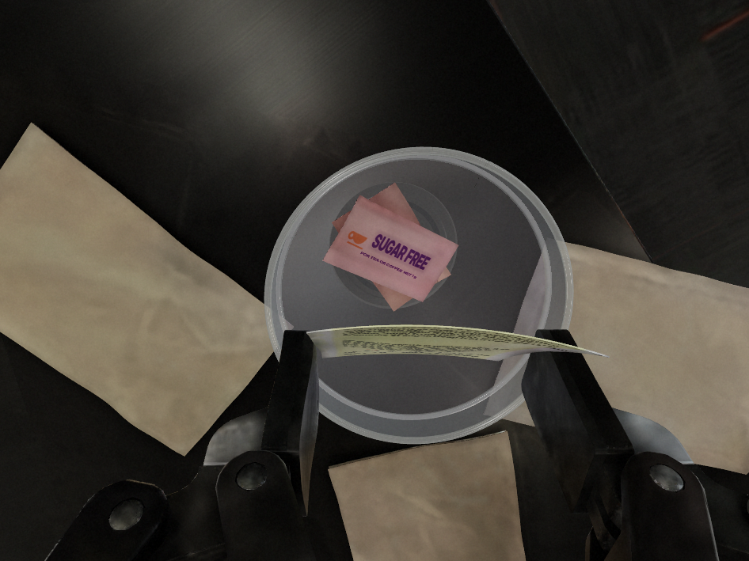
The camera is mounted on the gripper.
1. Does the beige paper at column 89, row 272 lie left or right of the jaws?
Left.
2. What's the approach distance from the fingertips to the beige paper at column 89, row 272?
11.6 cm.
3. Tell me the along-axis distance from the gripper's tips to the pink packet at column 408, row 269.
10.3 cm.
